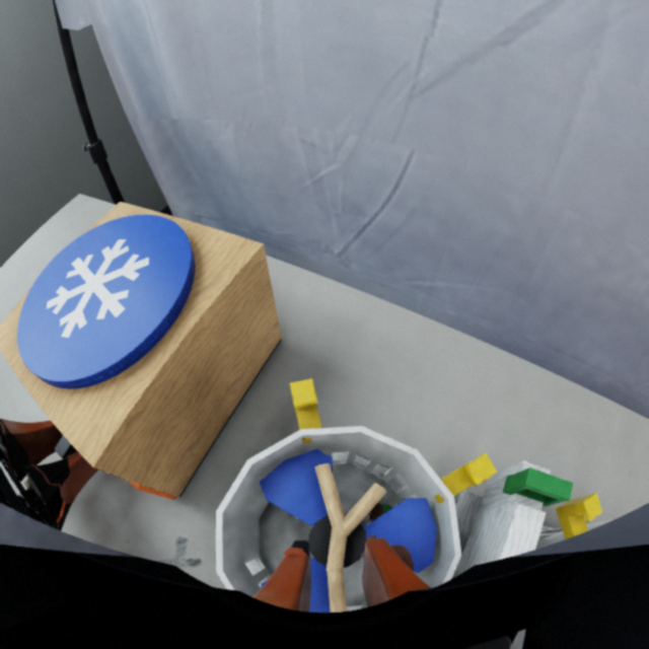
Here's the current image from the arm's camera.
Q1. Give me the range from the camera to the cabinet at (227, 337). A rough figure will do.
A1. Looks like 9 inches.

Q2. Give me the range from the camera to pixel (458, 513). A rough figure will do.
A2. Looks like 7 inches.

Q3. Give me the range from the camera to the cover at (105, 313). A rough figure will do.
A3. Looks like 7 inches.

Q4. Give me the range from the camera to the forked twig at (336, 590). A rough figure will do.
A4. Looks like 5 inches.

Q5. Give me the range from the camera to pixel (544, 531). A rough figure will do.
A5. Looks like 7 inches.

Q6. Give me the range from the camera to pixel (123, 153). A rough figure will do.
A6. Looks like 47 inches.

